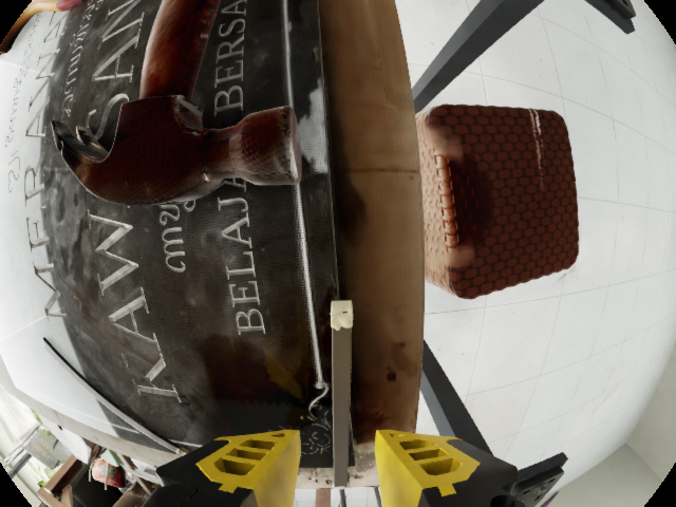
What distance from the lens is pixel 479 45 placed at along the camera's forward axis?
0.303 meters

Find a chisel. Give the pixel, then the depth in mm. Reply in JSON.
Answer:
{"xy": [340, 461], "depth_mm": 120}

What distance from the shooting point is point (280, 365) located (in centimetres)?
11.1

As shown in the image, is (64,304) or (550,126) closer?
(64,304)

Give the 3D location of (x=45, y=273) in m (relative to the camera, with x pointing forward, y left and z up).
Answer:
(0.101, 0.184, -0.012)

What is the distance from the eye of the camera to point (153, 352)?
0.110 m

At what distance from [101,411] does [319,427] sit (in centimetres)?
16.5

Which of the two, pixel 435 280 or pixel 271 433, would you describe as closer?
pixel 271 433

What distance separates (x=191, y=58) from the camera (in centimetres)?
7.0

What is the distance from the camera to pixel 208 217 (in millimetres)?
98

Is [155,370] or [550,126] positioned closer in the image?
[155,370]

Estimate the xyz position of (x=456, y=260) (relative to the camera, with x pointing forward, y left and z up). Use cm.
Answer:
(31.8, -14.8, -0.9)

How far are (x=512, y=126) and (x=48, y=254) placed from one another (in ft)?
1.590

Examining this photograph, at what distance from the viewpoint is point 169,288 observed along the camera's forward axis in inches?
4.08

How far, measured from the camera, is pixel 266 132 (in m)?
0.067

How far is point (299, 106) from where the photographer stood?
0.091 meters

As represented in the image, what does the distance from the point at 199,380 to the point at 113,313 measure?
0.058 m

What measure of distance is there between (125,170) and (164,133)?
0.020m
